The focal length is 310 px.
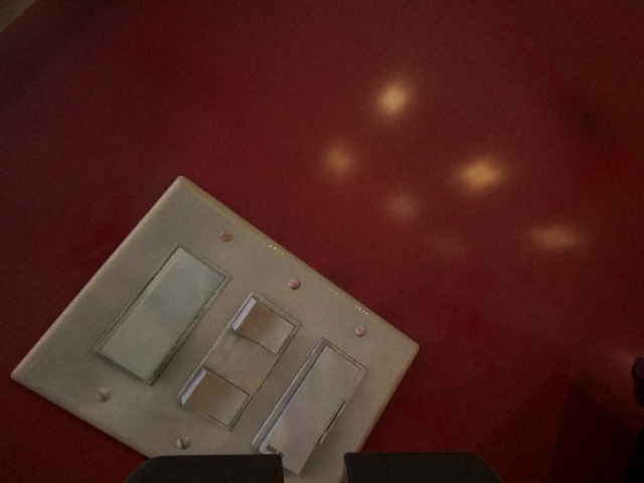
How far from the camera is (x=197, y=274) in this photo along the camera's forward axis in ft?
0.53

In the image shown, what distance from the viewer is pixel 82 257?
0.16 meters

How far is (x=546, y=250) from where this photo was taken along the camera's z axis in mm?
221

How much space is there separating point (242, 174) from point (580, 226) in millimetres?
241

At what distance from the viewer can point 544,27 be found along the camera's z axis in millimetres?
238

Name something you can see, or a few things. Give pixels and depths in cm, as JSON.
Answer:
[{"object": "switch plate", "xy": [331, 316], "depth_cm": 17.7}, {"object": "light switch", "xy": [232, 362], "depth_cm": 16.3}]

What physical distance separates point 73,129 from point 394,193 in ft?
0.60

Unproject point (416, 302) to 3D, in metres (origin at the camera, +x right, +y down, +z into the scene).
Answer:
(0.059, 0.038, 0.197)

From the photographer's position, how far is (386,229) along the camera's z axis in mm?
197

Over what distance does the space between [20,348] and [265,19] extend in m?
0.22

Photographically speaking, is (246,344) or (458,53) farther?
(458,53)

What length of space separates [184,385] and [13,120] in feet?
0.53

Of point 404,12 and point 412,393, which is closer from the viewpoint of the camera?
point 412,393

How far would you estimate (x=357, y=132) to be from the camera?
19.9 centimetres

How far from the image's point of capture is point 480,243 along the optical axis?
0.691ft

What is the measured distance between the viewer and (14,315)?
15.3cm

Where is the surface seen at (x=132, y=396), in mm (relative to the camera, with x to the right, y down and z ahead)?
(-93, 76, 153)

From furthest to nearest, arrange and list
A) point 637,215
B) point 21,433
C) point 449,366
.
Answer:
point 637,215, point 449,366, point 21,433
